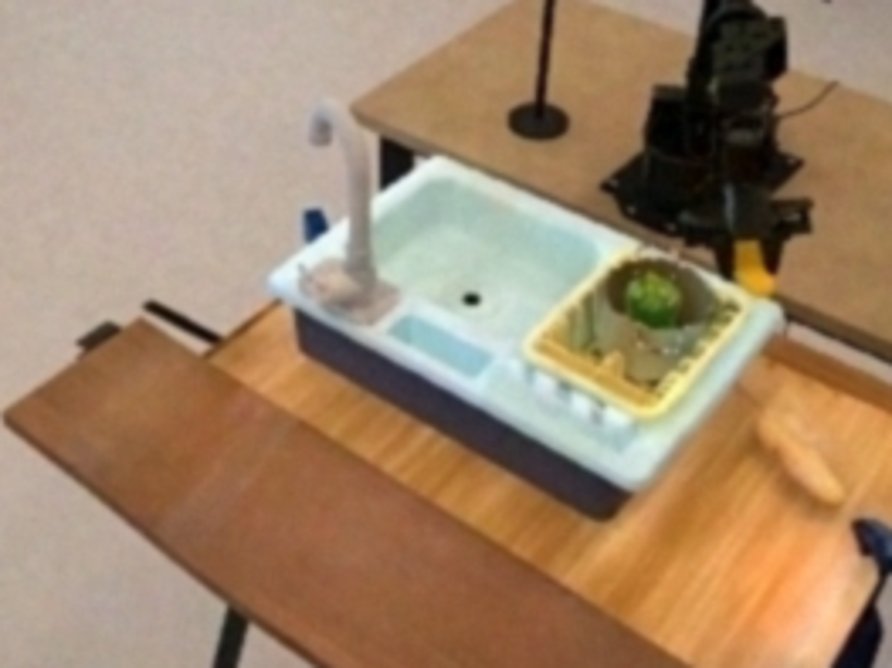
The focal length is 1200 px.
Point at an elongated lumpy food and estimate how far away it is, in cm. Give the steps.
Position in the image: (815, 473)
Endpoints: (759, 420), (844, 504)
Size in pixels = sqrt((844 - 759)**2 + (504 - 420)**2) = 120 px
True size ~ 9.7 cm
Depth = focal length * true size / size in pixels = 1200 * 9.7 / 120 = 97.0 cm
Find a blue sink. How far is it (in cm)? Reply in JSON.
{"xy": [446, 249], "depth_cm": 120.9}
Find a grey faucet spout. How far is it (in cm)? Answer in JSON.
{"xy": [334, 286], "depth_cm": 101.1}
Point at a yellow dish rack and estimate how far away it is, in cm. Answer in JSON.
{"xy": [629, 395], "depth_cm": 97.6}
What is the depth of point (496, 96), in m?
1.531
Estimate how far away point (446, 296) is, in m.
1.154
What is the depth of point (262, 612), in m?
0.811
